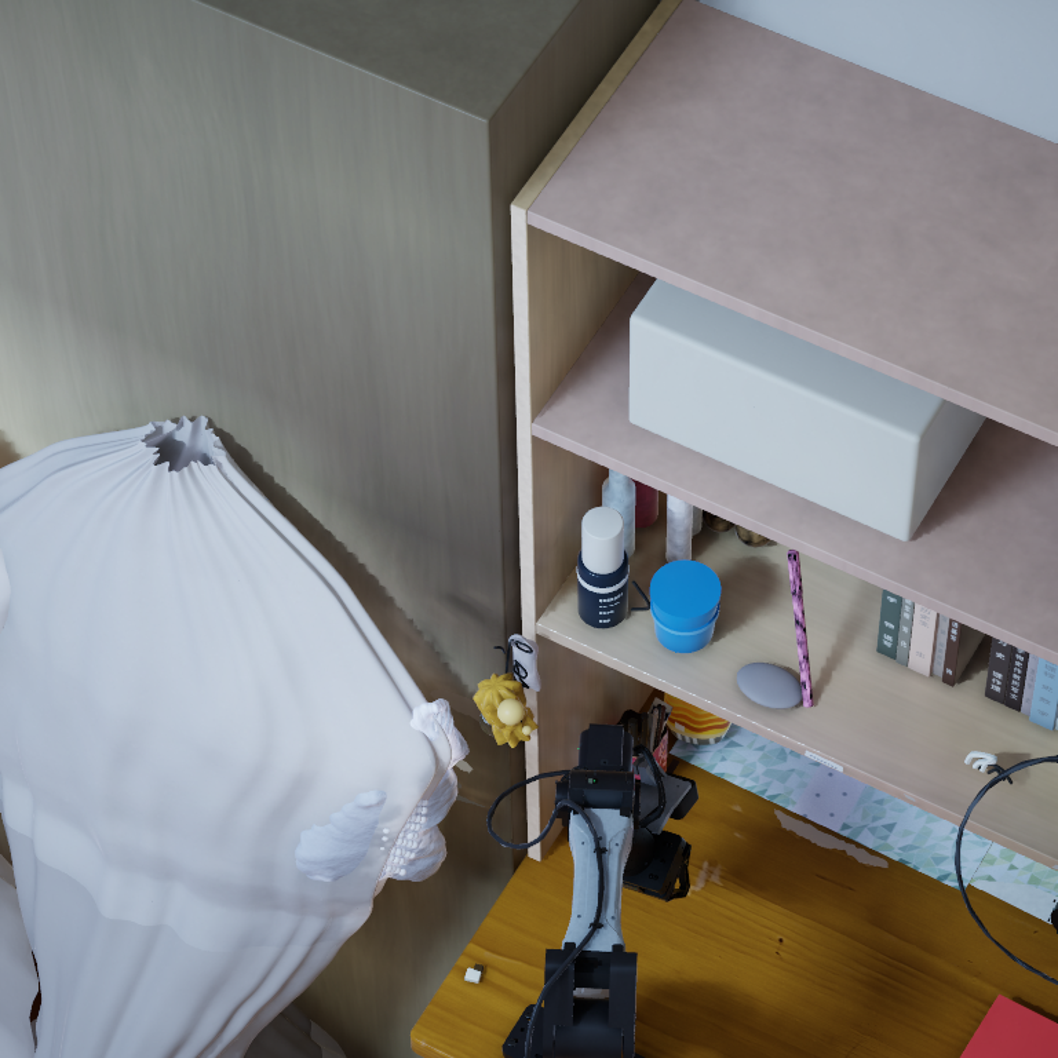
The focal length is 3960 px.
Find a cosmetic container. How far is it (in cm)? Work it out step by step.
Pixel: (595, 577)
Endpoints: (577, 567), (627, 567)
Apparent size = 627 - 577 = 50 px
Real size ≈ 5.1 cm
Distance = focal length · real size / apparent size = 3960 · 5.1 / 50 = 403.9 cm
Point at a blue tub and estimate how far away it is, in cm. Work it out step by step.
Pixel: (678, 601)
Endpoints: (685, 559), (685, 652)
Apparent size = 652 - 559 = 93 px
Real size ≈ 9.6 cm
Distance = focal length · real size / apparent size = 3960 · 9.6 / 93 = 408.8 cm
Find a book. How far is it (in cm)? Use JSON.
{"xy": [889, 602], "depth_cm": 397.3}
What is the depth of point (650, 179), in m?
3.575
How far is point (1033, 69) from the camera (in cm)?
353.9
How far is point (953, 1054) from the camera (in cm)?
430.9
